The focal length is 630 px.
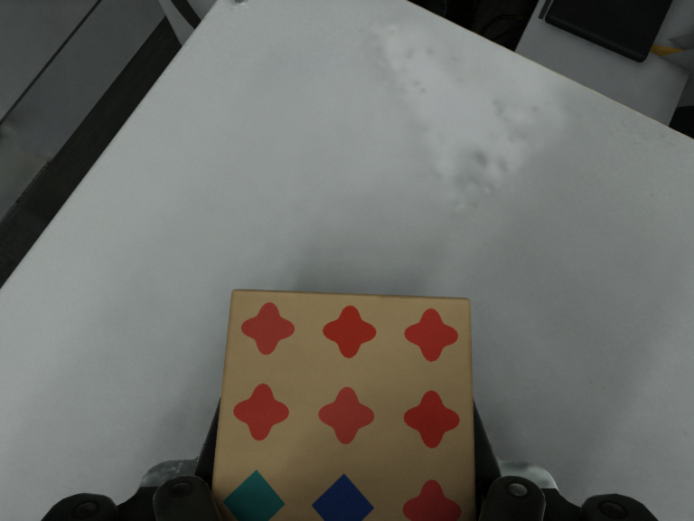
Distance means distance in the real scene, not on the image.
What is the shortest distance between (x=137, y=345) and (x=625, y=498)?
0.180m

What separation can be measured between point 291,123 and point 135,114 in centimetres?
6.8

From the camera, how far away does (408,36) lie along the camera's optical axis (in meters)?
0.285

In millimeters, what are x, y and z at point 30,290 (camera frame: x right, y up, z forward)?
(-127, -12, 250)

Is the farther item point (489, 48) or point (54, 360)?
point (489, 48)

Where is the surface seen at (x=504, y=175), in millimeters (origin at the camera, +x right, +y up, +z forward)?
(67, 36, 267)

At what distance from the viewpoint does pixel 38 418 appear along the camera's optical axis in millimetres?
236

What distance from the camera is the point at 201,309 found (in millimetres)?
249

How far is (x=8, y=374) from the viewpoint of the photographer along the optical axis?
0.240 m

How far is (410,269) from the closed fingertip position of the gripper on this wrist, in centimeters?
8.5

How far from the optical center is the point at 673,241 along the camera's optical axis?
0.260 m

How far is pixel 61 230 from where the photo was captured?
257mm

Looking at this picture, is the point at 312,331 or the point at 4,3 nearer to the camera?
the point at 312,331

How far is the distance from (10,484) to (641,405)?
239 mm

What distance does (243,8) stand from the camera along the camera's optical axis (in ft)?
0.944

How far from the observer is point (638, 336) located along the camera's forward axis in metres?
0.248

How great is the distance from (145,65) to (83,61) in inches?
4.45

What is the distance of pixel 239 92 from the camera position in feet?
0.904

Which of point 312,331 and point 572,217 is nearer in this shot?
point 312,331

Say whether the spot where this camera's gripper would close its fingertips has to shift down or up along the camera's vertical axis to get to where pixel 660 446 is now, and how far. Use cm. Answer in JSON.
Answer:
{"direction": "down", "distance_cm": 2.4}

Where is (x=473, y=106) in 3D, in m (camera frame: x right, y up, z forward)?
(0.055, 0.068, 0.275)

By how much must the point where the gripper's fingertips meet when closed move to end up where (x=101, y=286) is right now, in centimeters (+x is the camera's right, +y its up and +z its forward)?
(-9.9, 3.5, 6.5)

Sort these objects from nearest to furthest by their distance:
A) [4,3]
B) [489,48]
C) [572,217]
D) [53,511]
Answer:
[53,511] < [572,217] < [489,48] < [4,3]

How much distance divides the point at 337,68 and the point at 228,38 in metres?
0.052

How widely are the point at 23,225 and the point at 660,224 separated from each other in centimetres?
113.8

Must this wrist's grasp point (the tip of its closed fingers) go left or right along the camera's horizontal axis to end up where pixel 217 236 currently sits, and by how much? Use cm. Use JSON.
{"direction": "left", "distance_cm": 5.3}

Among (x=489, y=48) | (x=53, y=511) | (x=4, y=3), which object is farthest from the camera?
(x=4, y=3)
